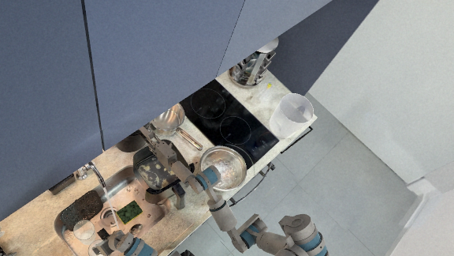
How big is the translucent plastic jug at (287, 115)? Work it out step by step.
Real span: about 22.4 cm
Edge pixels: (271, 130), (307, 99)
Span in the image = sqrt((307 - 271)^2 + (130 - 99)^2) = 48 px
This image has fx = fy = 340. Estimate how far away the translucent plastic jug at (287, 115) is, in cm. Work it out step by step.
Distance from the camera = focal length * real span / span in the image = 340 * 22.4 / 48 = 158.7 cm
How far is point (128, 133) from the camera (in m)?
0.890
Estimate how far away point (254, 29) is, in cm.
96.5
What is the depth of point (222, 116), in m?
1.684
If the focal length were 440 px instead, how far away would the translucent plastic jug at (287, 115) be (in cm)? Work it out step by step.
Distance from the camera = focal length * real span / span in the image = 440 * 22.4 / 48 = 205.3 cm
